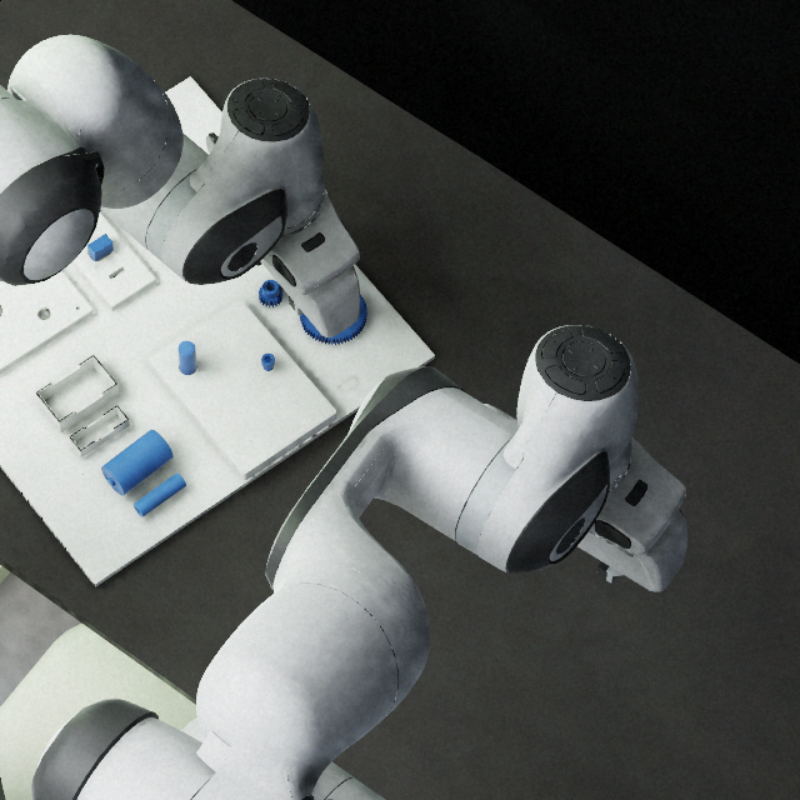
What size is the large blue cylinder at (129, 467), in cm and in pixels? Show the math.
True size ≈ 6.3 cm
Edges: (108, 484), (164, 441)
Apparent size = √((164 - 108)² + (484 - 441)²) = 71 px
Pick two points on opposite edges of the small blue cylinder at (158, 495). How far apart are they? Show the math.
True size ≈ 5.3 cm
Edges: (136, 512), (183, 477)
Apparent size = √((183 - 136)² + (512 - 477)²) = 59 px
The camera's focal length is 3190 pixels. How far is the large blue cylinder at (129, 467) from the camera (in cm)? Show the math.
Distance = focal length × true size / apparent size = 3190 × 6.3 / 71 = 283.1 cm
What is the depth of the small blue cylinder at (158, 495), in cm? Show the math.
Distance = focal length × true size / apparent size = 3190 × 5.3 / 59 = 286.6 cm
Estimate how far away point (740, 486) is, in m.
2.902
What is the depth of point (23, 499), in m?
2.878
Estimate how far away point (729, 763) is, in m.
2.778
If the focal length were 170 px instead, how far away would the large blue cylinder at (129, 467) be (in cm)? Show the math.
Distance = focal length × true size / apparent size = 170 × 6.3 / 71 = 15.1 cm
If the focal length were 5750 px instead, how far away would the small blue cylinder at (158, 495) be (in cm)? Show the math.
Distance = focal length × true size / apparent size = 5750 × 5.3 / 59 = 516.5 cm
